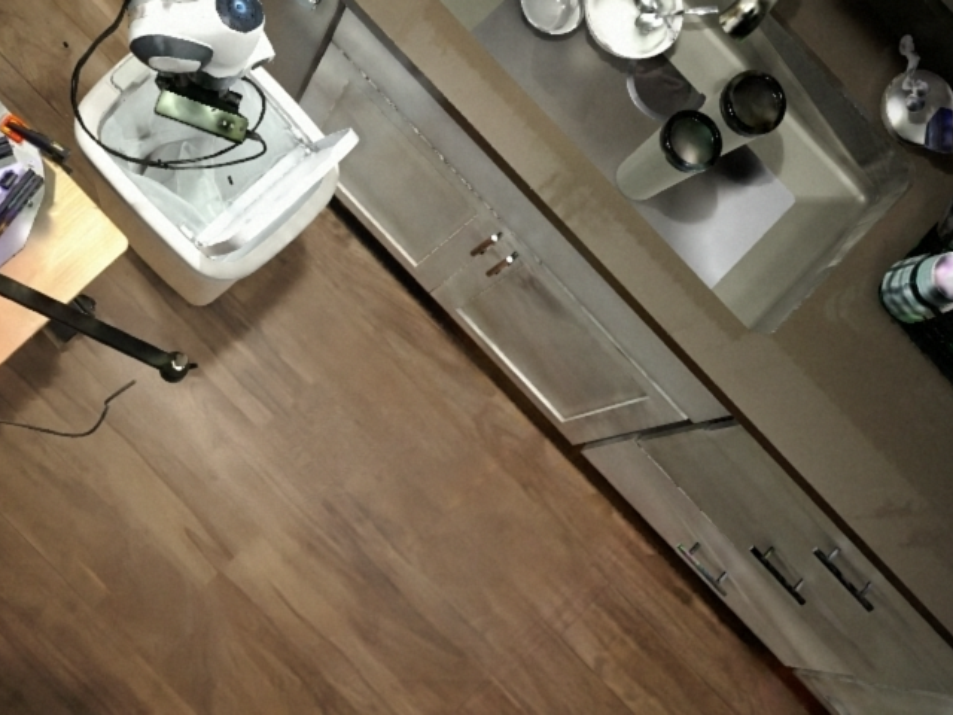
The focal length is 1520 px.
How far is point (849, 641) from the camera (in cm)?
263.5
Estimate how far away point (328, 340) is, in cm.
304.2
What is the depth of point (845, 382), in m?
2.27
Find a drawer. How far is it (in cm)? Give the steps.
Pixel: (624, 465)
Edges: (607, 439), (829, 671)
Size in pixels = √((829 − 607)² + (671 − 439)²) = 321 px
Real size ≈ 60.8 cm
Distance = focal length × real size ÷ size in pixels = 1520 × 60.8 ÷ 321 = 287.9 cm
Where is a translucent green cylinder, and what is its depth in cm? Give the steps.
Pixel: (678, 160)
Edges: (649, 137), (687, 177)
Size in pixels = √((687 − 649)² + (177 − 137)²) = 55 px
Real size ≈ 8.5 cm
Distance = focal length × real size ÷ size in pixels = 1520 × 8.5 ÷ 55 = 234.9 cm
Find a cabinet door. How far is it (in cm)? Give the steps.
Pixel: (524, 323)
Edges: (470, 262), (630, 431)
Size in pixels = √((630 − 470)² + (431 − 262)²) = 233 px
Real size ≈ 41.0 cm
Distance = focal length × real size ÷ size in pixels = 1520 × 41.0 ÷ 233 = 267.5 cm
